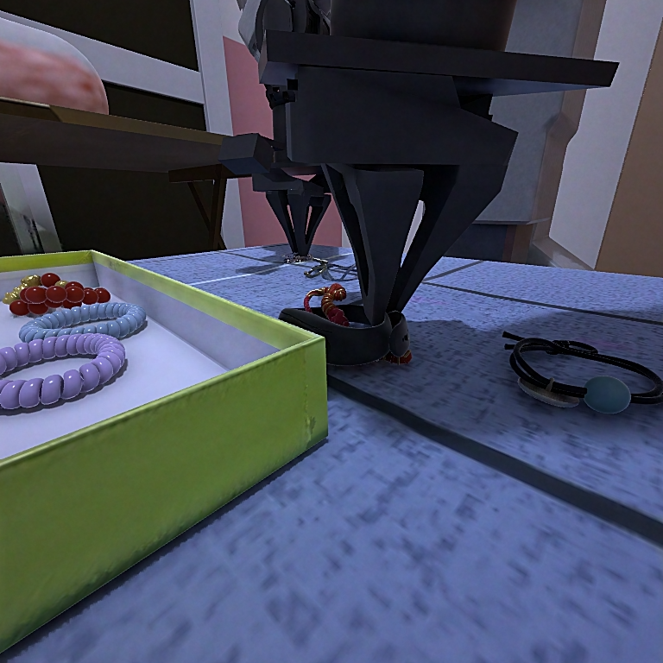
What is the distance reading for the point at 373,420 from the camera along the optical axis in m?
0.109

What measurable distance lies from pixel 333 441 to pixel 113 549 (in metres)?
0.057

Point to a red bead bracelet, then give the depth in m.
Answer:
[28, 293], 0.196 m

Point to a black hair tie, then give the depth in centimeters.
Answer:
(612, 394), 10.4 centimeters

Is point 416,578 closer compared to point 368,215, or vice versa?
point 416,578

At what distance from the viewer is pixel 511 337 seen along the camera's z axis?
0.148m

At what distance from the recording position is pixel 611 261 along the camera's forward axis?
4.167 ft

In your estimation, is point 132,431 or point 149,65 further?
point 149,65

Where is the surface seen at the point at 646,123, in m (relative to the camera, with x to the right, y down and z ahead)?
(1.060, -0.699, 1.113)

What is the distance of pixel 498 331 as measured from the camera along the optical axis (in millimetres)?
183

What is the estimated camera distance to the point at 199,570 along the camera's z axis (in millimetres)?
65

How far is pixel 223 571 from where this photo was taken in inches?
2.56

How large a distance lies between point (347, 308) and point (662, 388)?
0.131m

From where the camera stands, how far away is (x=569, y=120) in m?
0.450

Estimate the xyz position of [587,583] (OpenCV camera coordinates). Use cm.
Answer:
(4.7, 4.6, 6.1)

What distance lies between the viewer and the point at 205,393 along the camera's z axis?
66mm

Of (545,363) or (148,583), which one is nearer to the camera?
(148,583)

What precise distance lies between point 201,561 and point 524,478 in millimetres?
78

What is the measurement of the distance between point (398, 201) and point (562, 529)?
94mm

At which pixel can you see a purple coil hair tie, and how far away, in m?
[66,387], 0.114 m
